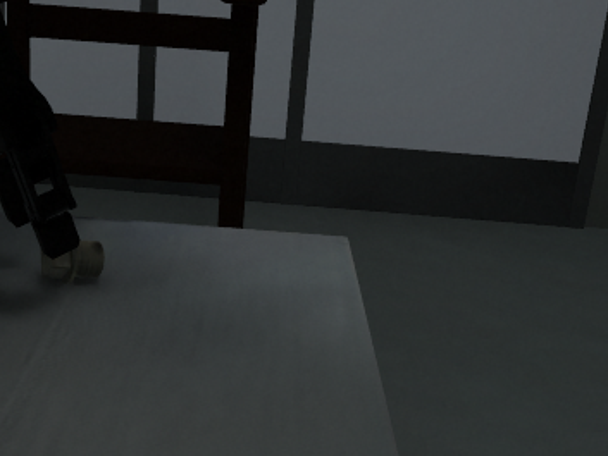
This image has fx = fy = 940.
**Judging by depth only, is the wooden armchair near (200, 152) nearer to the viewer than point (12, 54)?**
no

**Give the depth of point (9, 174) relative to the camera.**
47.9 cm

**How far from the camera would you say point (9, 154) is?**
41.8 cm

